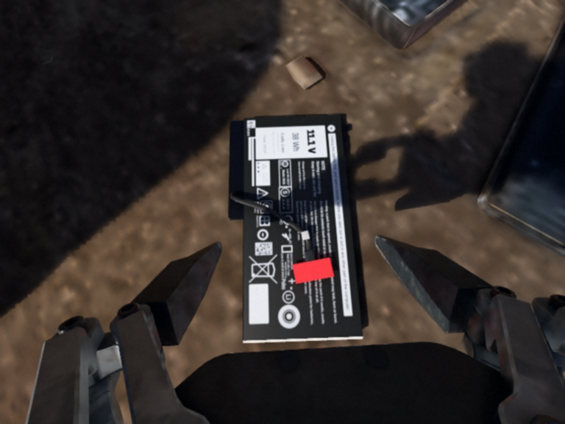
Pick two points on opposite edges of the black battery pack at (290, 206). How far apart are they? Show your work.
Real size ≈ 17.6 cm
Edge pixels: (285, 116), (299, 340)
Size in pixels = √((299 − 285)² + (340 − 116)²) = 224 px
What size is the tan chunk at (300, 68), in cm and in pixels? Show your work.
Real size ≈ 2.9 cm
Edge pixels: (294, 59), (312, 84)
Size in pixels = √((312 − 294)² + (84 − 59)²) = 31 px
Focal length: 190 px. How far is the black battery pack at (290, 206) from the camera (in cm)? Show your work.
Depth = focal length × real size ÷ size in pixels = 190 × 17.6 ÷ 224 = 14.9 cm
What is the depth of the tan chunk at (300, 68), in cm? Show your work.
Depth = focal length × real size ÷ size in pixels = 190 × 2.9 ÷ 31 = 17.8 cm
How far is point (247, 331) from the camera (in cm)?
13.5
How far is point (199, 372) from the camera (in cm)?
4.2
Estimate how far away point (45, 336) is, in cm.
14.2
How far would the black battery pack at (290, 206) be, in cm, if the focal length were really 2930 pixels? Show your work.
Depth = focal length × real size ÷ size in pixels = 2930 × 17.6 ÷ 224 = 230.2 cm
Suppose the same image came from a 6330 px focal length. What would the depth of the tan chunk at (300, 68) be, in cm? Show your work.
Depth = focal length × real size ÷ size in pixels = 6330 × 2.9 ÷ 31 = 592.2 cm
